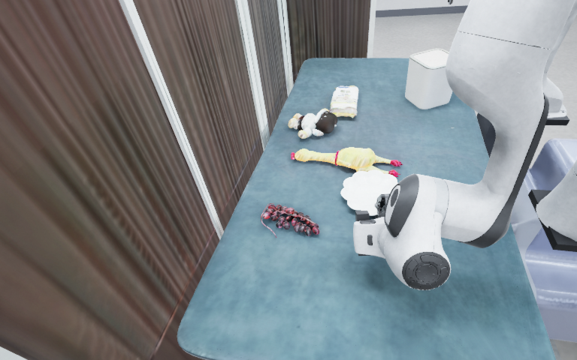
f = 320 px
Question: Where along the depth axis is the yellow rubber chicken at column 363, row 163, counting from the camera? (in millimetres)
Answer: 916 millimetres.

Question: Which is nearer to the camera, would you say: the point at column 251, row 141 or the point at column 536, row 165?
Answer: The point at column 536, row 165.

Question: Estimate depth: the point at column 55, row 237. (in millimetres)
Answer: 472 millimetres.

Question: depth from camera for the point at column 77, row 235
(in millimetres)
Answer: 511 millimetres.

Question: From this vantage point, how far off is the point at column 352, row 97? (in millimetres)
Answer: 1204 millimetres.

